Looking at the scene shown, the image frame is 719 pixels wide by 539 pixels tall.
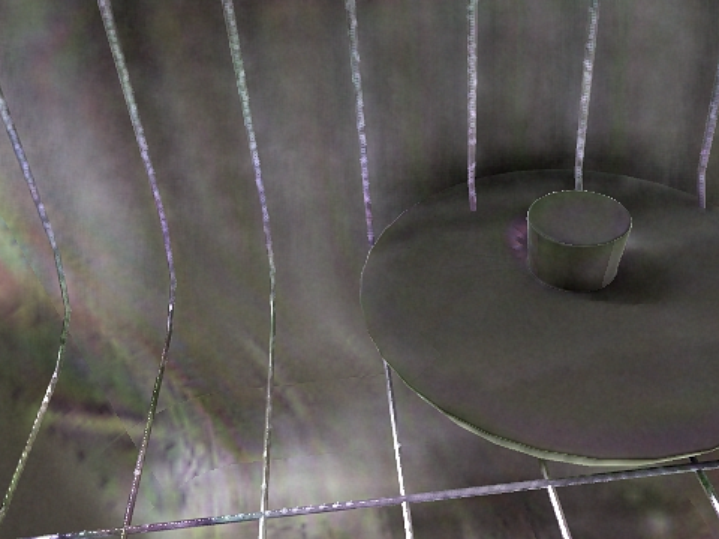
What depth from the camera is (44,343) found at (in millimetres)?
150

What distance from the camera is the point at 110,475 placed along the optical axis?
176 millimetres

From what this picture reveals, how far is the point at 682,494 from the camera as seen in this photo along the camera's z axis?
0.569 feet

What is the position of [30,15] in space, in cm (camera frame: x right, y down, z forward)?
(-6.4, -4.9, 12.0)

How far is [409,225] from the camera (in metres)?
0.132

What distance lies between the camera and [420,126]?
141 millimetres

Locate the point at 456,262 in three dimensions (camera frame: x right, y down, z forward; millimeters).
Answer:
(18, -1, 120)

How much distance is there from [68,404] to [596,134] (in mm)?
144

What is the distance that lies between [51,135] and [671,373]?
0.412ft

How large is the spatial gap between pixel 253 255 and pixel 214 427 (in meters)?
0.063

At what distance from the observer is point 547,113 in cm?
14.1

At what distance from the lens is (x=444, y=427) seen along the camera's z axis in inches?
7.54

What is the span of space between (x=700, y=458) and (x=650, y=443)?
99 mm

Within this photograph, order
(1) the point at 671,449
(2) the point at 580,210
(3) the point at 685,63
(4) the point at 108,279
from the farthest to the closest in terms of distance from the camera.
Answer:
(4) the point at 108,279
(3) the point at 685,63
(2) the point at 580,210
(1) the point at 671,449

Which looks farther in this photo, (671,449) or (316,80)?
(316,80)

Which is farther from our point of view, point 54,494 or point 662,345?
point 54,494

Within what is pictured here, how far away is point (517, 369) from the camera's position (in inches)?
3.94
